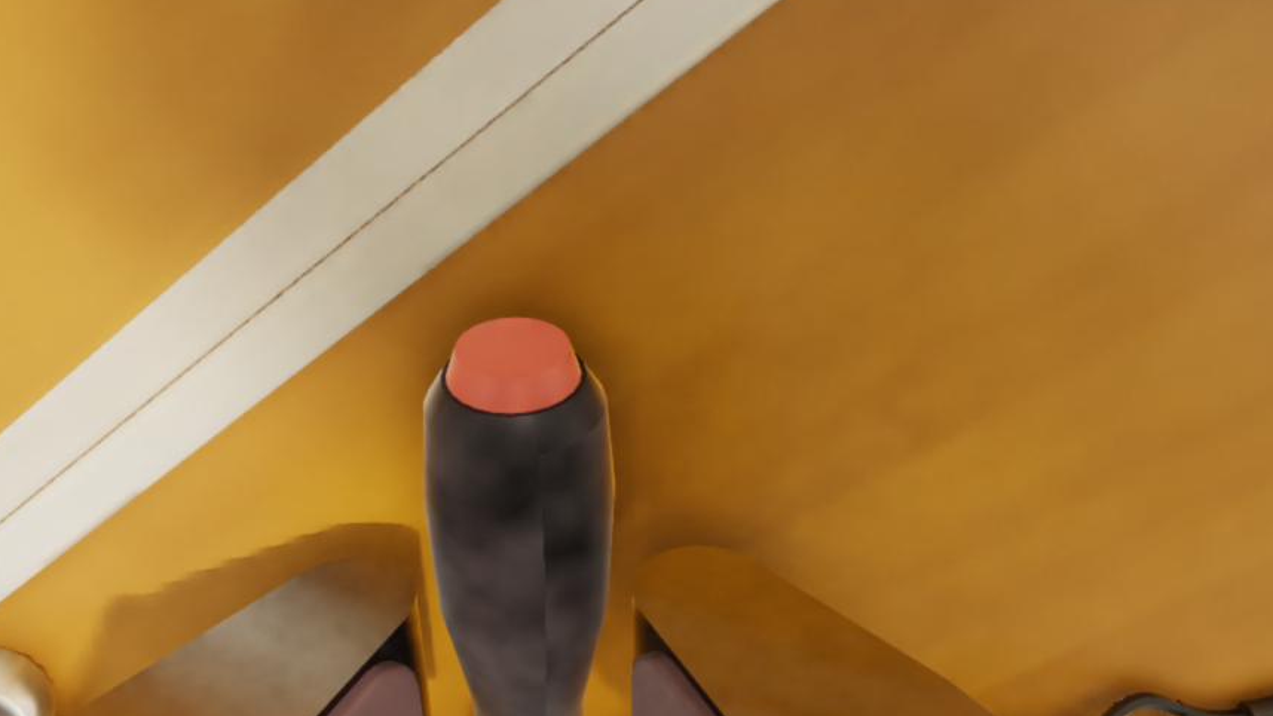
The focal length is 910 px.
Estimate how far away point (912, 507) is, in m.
0.159
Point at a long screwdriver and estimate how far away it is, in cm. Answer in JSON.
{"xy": [536, 507], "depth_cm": 10.7}
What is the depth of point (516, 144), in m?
0.125
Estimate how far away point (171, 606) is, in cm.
16.9
